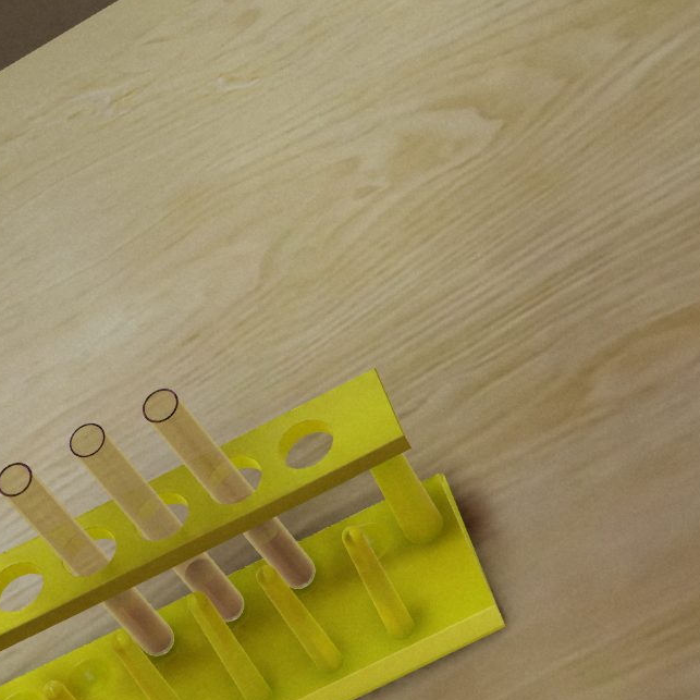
The distance from the camera to the surface at (86, 40) is 1.61 m.
The range offset of the surface at (473, 64) beyond the clear test tube at (97, 443) is 0.26 m.
The surface at (422, 608) appears at a camera distance of 1.32 m.
The camera is separated from the surface at (469, 82) by 1.50 m.
The actual distance between the surface at (547, 215) and the surface at (473, 64) is close to 0.11 m.
Taking the surface at (355, 618) as the reference, the surface at (369, 47) is farther away by 0.21 m.
The surface at (547, 215) lies at roughly 1.44 m from the camera.
